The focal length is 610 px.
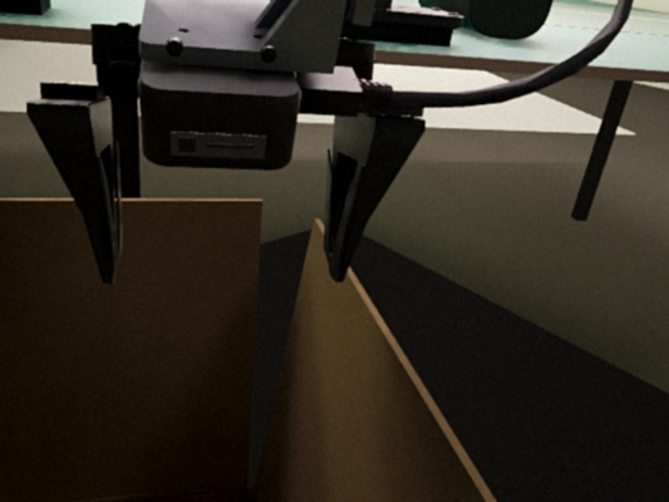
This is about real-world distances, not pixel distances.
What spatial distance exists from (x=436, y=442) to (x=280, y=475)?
224mm

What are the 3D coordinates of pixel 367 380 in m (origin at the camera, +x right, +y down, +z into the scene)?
(0.016, 0.064, 0.300)

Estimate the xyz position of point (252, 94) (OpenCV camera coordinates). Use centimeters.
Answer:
(-2.1, -4.0, 15.4)

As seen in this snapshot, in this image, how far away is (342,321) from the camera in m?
0.337

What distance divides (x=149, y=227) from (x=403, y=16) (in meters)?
0.313

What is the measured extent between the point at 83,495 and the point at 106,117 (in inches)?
13.15

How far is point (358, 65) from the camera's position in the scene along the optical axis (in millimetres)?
223

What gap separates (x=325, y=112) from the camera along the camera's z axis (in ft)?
0.573

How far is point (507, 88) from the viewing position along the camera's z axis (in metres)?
0.194

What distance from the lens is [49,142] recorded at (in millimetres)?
209

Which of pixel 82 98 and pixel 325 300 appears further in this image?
pixel 325 300

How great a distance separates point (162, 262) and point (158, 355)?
0.238ft

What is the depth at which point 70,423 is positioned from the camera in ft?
1.417

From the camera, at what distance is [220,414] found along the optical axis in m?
0.466

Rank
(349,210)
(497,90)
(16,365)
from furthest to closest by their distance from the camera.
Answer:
1. (16,365)
2. (349,210)
3. (497,90)

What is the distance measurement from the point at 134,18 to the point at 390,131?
0.381 metres

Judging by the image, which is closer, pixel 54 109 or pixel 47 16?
pixel 54 109

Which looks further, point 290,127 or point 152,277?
point 152,277

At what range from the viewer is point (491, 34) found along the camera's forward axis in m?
0.692

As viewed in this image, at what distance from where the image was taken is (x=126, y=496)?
468 mm

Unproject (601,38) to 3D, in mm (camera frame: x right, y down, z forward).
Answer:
(94, -75, 219)

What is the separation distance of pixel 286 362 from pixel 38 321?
171 mm

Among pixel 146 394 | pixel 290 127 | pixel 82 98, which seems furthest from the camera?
pixel 146 394
